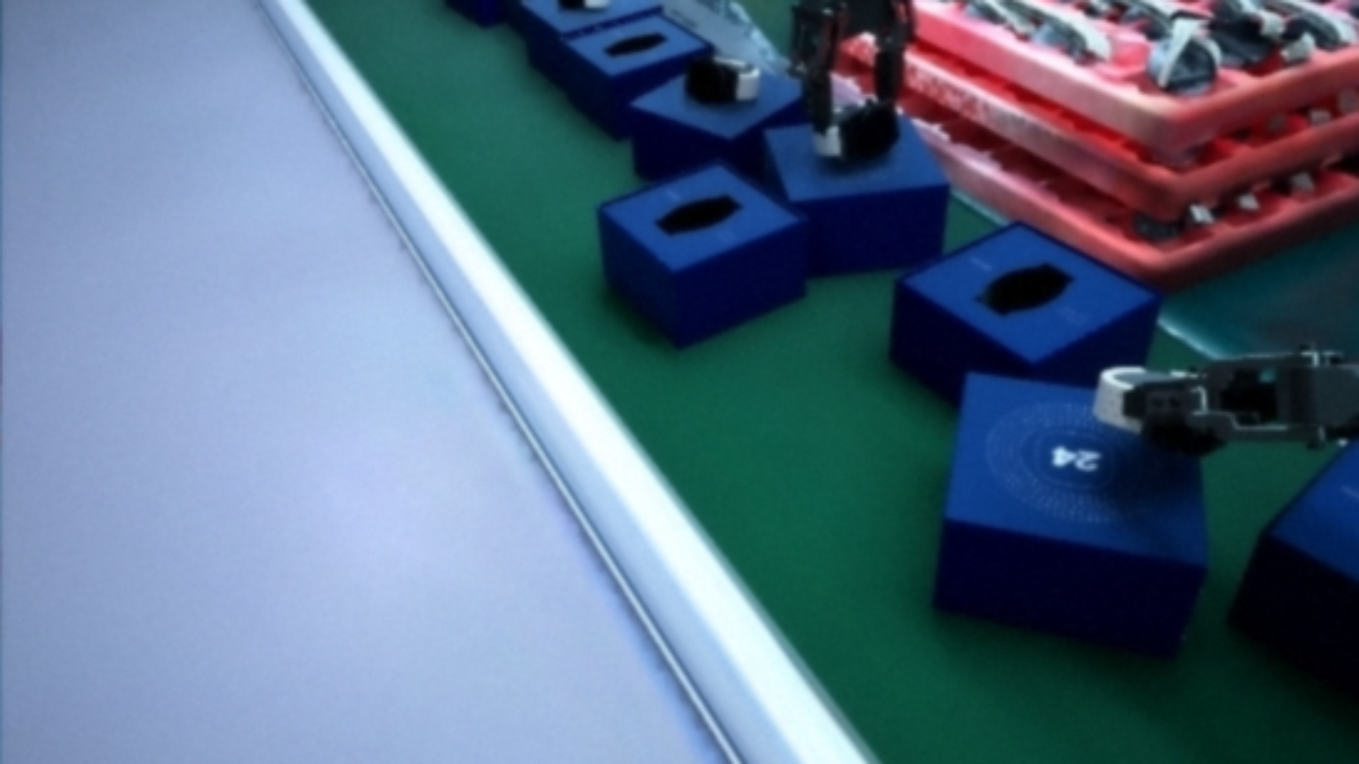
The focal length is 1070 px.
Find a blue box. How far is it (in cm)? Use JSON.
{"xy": [735, 256], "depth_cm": 80.2}
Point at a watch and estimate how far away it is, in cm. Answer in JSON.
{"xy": [851, 135], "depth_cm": 83.7}
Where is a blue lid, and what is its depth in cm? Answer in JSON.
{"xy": [1040, 534], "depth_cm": 55.1}
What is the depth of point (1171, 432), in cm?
53.1
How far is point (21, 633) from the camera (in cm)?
67.1
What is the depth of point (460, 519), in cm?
70.7
